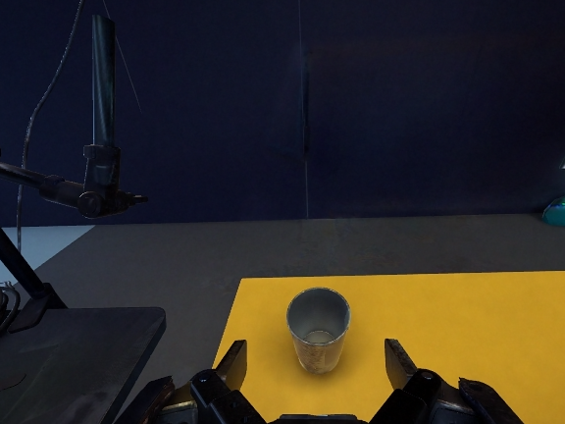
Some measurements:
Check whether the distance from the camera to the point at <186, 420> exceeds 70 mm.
Yep.

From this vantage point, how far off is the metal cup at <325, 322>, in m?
Approximately 0.284 m.

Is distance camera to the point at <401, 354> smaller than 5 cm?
Nope.

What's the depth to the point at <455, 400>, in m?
Approximately 0.092 m.

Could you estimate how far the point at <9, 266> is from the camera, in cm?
Approximately 37.2 cm.

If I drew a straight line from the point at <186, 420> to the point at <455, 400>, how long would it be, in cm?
Approximately 11.4 cm.

